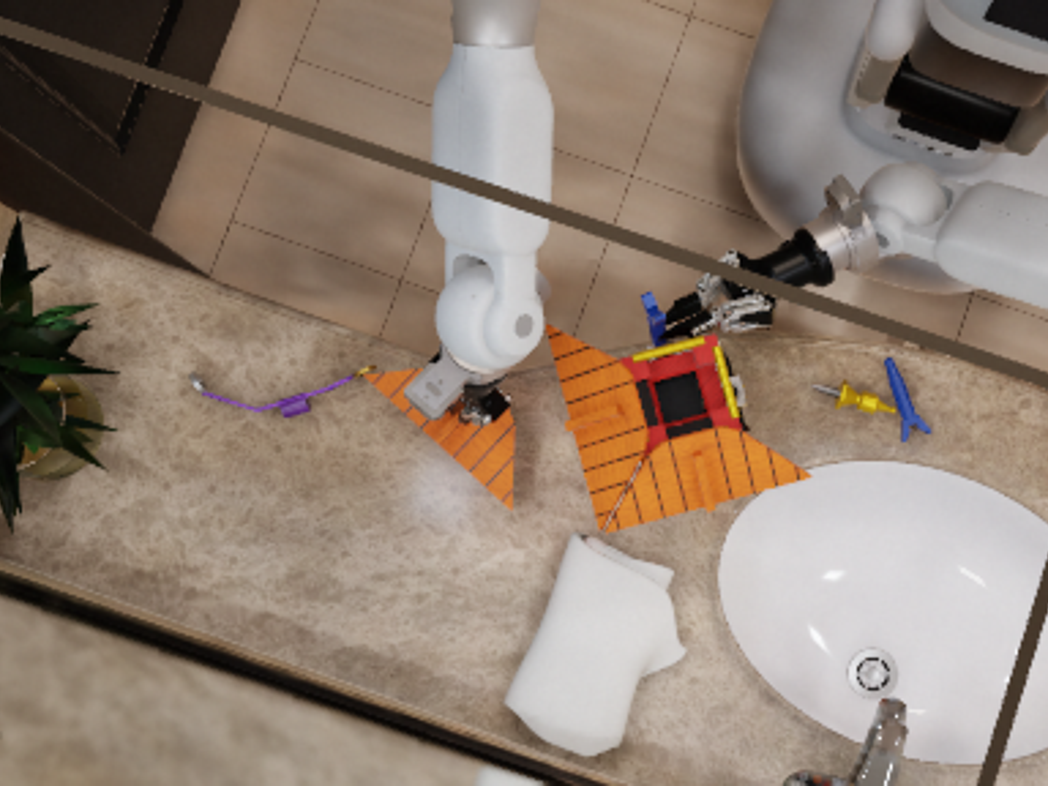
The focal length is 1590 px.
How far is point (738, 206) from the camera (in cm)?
268.6
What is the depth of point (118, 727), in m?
1.107
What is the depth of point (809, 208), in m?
2.440
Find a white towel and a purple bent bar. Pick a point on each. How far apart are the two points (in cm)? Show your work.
White towel: pixel (558, 672), depth ≈ 174.5 cm
Purple bent bar: pixel (298, 402), depth ≈ 180.6 cm
Offset across the image ≈ 42.0 cm
Depth offset = 180.6 - 174.5 = 6.1 cm
Total distance = √(offset across the image² + depth offset²) = √(42.0² + 6.1²) = 42.4 cm
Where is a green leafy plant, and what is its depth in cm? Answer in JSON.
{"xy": [12, 429], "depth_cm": 163.7}
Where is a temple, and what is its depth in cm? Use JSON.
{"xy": [629, 427], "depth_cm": 161.4}
